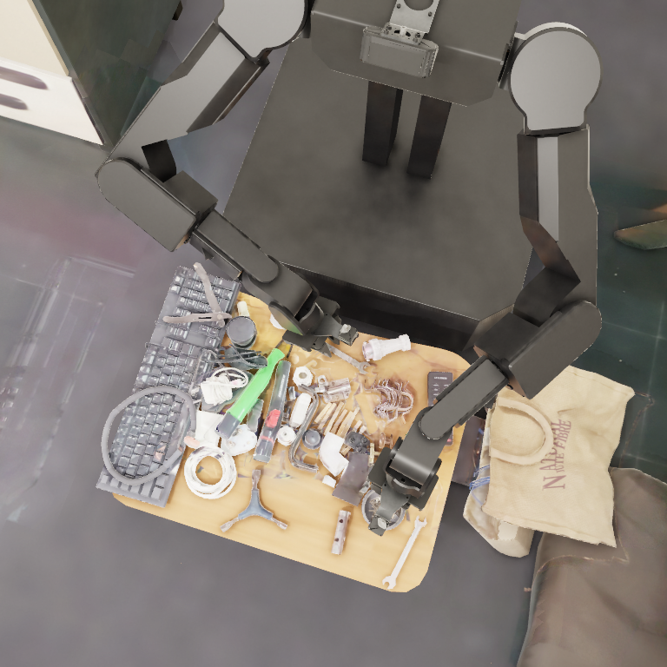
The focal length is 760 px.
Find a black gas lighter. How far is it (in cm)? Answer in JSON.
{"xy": [273, 412], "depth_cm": 136.3}
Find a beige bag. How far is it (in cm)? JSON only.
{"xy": [570, 428], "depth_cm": 154.1}
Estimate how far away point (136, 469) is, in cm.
134.5
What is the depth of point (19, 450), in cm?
161.3
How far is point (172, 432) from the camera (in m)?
1.366
